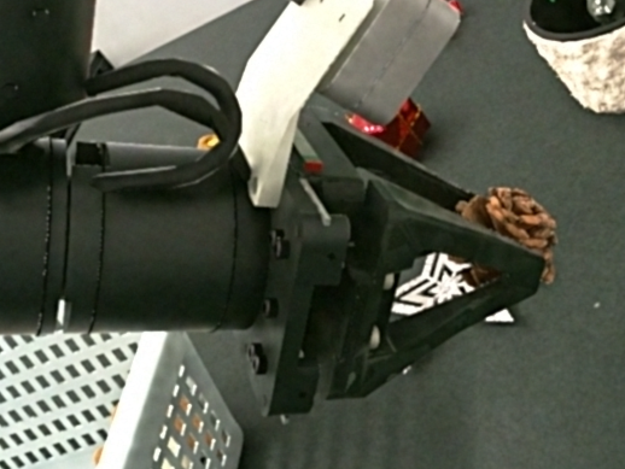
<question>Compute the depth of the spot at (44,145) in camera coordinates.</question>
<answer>approx. 26.3 cm</answer>
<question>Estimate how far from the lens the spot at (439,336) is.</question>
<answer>approx. 29.5 cm</answer>
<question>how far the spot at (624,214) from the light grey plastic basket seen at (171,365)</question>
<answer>approx. 22.1 cm</answer>
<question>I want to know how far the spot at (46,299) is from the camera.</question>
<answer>approx. 25.4 cm</answer>
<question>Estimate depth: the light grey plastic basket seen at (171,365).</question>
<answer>approx. 37.7 cm</answer>
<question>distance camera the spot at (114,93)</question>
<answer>approx. 92.3 cm</answer>
